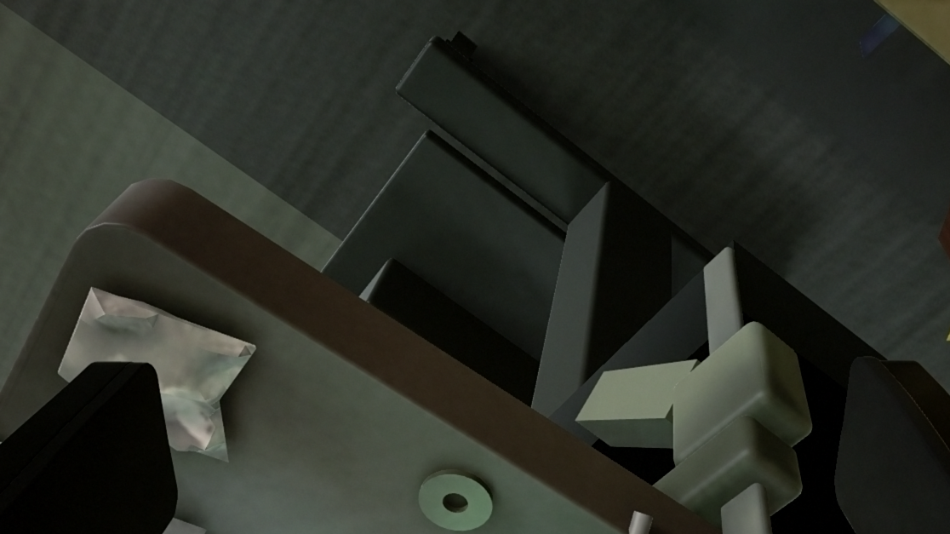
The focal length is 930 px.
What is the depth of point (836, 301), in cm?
113.7
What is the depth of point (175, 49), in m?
1.070
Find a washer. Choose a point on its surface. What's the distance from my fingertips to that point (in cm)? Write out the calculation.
Where the fingertips would meet: at (512, 387), depth ≈ 12.9 cm
Washer: at (455, 519), depth ≈ 25.1 cm
Ahead = object depth - fingertip depth = 25.1 - 12.9 = 12.2 cm
Right of the fingertips ≈ -2.0 cm
Down from the fingertips ≈ 4.6 cm
Distance = √(ahead² + right² + down²) = √(12.2² + (-2.0)² + 4.6²) = 13.2 cm
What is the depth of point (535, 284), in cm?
102.3
